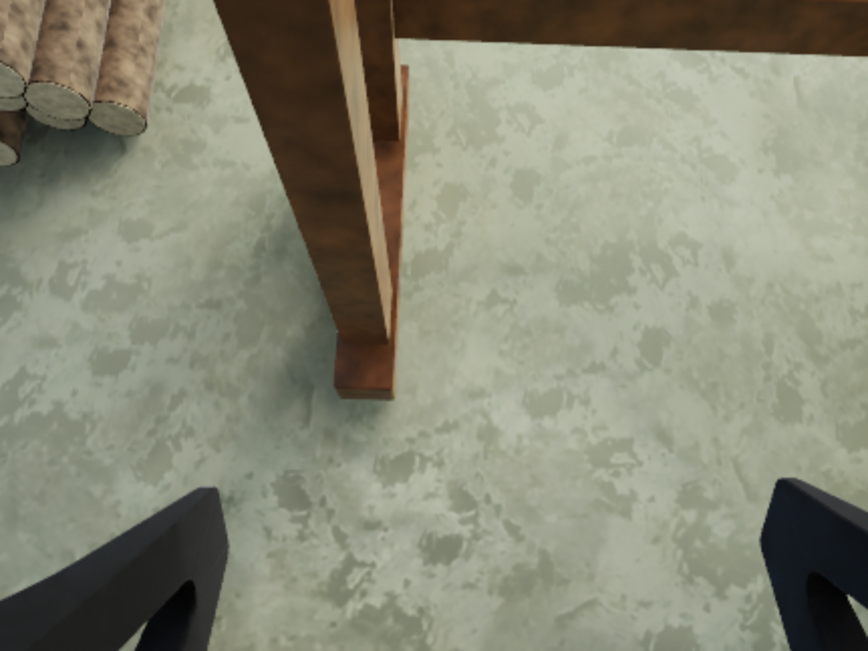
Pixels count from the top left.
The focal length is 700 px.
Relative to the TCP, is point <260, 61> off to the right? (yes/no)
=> no
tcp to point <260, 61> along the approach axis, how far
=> around 0.313 m
